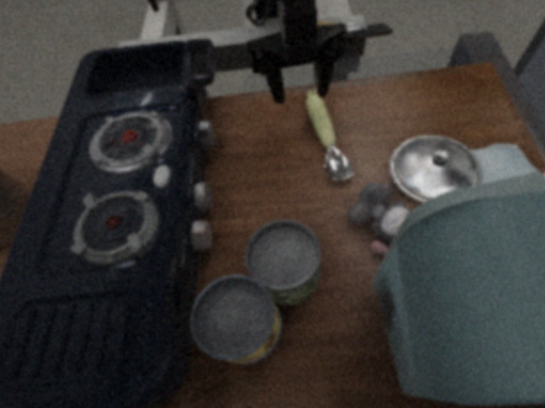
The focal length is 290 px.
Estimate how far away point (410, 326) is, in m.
0.17
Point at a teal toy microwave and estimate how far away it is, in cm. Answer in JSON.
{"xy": [465, 266], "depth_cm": 12.9}
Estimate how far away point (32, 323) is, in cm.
23.4
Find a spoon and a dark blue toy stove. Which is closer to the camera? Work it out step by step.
Spoon: at (321, 120), depth ≈ 35.0 cm
Dark blue toy stove: at (122, 293), depth ≈ 24.0 cm
Comparison: 24.0 < 35.0
Closer to the camera: dark blue toy stove
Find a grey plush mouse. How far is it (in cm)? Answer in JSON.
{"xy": [387, 230], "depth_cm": 27.6}
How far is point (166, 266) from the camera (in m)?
0.24
